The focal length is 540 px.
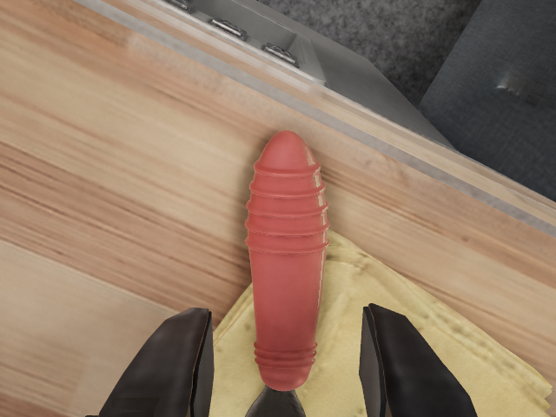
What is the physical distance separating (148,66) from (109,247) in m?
0.058

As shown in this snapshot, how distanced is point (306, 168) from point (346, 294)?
4.5 cm

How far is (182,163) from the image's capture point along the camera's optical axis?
157 millimetres

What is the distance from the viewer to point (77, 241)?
16.8 cm

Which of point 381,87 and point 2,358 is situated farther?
point 381,87

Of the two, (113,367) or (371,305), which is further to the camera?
(113,367)

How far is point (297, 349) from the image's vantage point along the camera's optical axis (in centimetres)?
16.9

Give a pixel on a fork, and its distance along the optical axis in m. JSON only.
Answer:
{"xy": [292, 265], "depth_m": 0.154}

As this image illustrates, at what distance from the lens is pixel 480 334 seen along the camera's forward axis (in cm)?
17.8

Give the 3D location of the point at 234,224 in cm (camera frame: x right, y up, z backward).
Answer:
(-1.3, -0.5, -16.5)

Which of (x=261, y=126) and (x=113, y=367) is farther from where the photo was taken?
(x=113, y=367)

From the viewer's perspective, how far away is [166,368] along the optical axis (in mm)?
119

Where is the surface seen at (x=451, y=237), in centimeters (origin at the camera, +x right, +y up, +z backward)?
(5.3, -0.9, -16.7)

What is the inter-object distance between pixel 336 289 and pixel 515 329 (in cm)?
6.4

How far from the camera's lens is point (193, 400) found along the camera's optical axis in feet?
0.367

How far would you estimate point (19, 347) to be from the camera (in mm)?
184

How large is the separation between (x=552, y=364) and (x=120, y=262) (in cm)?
14.9

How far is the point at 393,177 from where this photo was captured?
15.9cm
